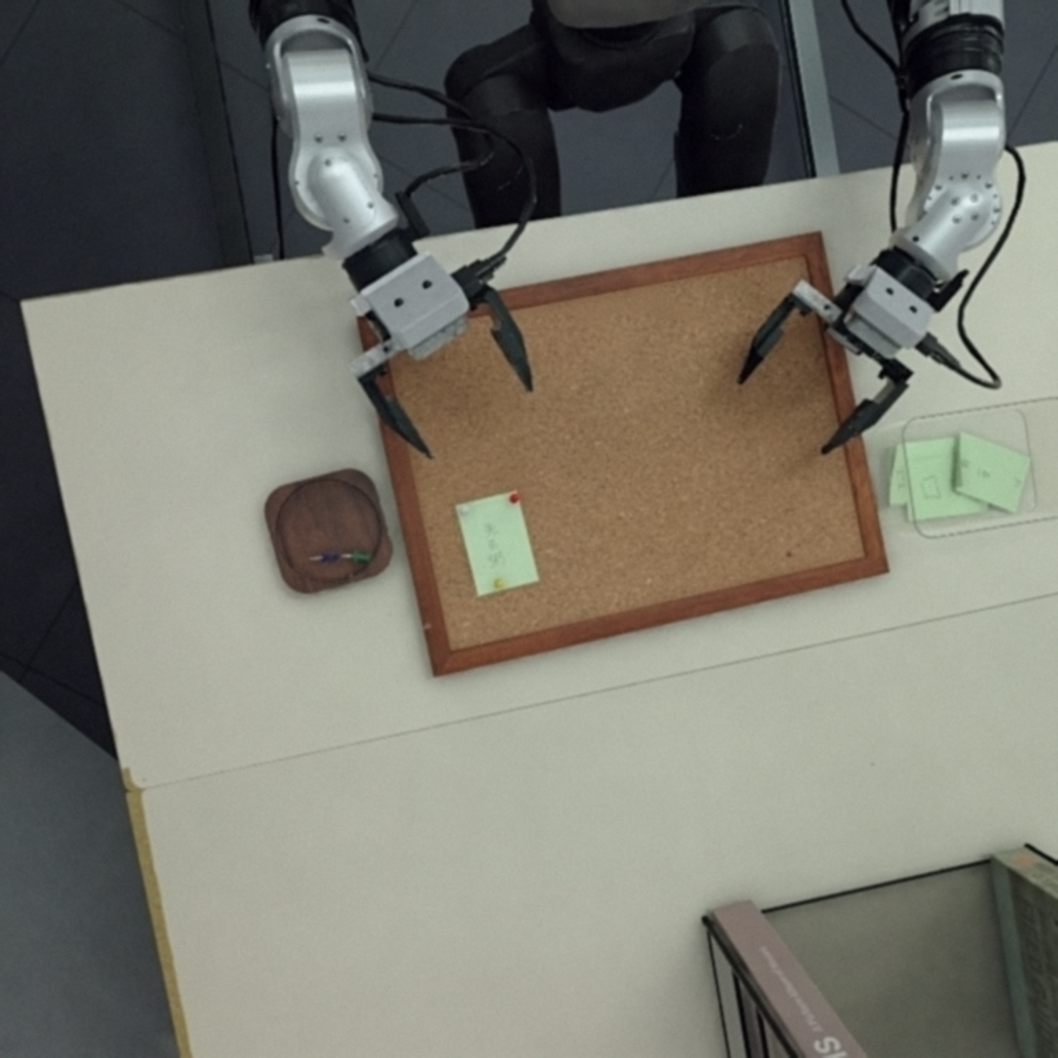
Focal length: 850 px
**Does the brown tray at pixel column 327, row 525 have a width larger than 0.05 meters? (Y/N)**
Y

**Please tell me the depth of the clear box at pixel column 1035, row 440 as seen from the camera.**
0.750 meters

